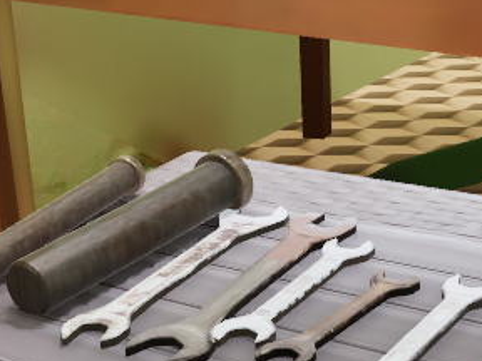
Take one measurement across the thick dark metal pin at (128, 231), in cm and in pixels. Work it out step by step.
Actual span ≈ 2.9 cm
Edges: (116, 208), (142, 257)
Apparent span = √((142 − 116)² + (257 − 208)²) = 55 px
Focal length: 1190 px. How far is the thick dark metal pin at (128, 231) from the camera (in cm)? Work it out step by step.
Depth = focal length × actual span ÷ apparent span = 1190 × 2.9 ÷ 55 = 62.7 cm
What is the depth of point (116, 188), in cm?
72.8
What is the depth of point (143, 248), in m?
0.64
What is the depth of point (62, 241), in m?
0.61
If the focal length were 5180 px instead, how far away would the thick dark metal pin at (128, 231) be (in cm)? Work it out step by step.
Depth = focal length × actual span ÷ apparent span = 5180 × 2.9 ÷ 55 = 273.1 cm
